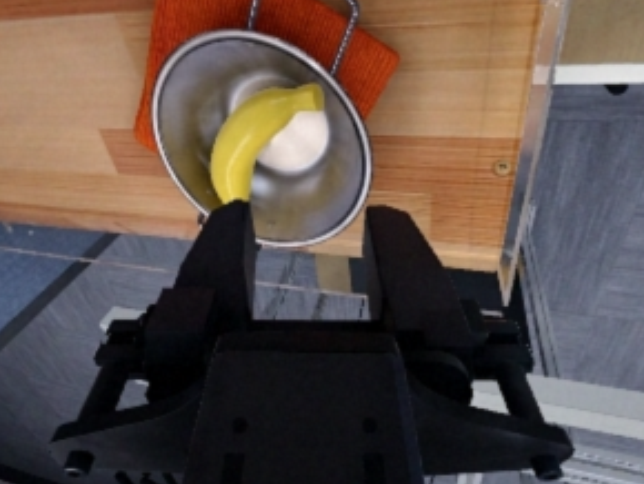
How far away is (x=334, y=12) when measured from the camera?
0.482 feet

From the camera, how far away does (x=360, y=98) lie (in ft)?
0.54

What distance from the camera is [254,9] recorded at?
129 mm

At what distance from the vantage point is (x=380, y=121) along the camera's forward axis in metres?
0.18

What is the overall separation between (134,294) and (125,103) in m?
1.43

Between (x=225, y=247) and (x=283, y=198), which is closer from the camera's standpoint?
(x=225, y=247)

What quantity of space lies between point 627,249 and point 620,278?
0.08m

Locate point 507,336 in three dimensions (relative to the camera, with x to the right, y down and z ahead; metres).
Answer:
(0.044, 0.022, 0.101)

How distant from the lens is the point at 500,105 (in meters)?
0.16

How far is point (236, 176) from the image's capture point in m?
0.18

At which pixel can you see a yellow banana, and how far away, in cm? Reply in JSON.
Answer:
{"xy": [254, 129], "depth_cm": 16.5}

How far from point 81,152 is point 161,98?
0.11 metres

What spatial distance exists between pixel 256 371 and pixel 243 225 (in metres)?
0.06

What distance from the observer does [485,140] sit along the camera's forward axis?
17.1 cm

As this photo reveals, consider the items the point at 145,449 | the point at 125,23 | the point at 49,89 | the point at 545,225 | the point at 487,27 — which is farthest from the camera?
the point at 545,225

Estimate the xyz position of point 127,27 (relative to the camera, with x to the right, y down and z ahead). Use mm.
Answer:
(-93, -102, 179)

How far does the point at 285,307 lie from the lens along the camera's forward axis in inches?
51.42

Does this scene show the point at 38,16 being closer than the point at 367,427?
No
